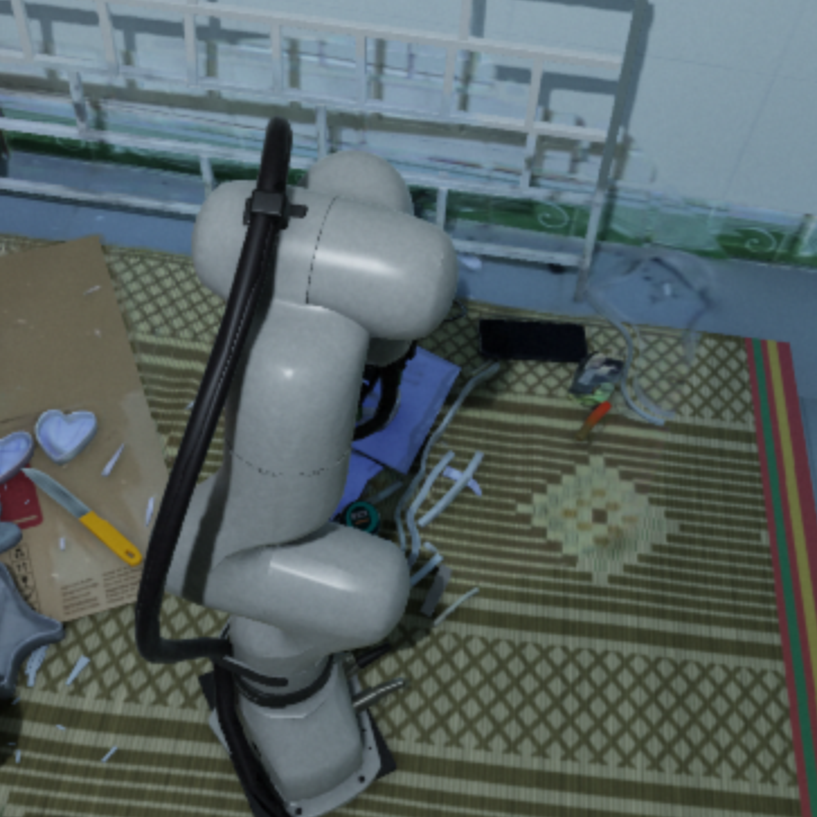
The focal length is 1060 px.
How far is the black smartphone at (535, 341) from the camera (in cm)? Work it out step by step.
Real span ≈ 17.4 cm
Opposite edges: (479, 338), (587, 344)
Span in the image = sqrt((587 - 479)^2 + (344 - 338)^2) = 108 px
Depth = focal length * real span / span in the image = 1060 * 17.4 / 108 = 170.8 cm
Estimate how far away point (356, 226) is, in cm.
84.3
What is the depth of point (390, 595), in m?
0.990
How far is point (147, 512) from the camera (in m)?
1.434
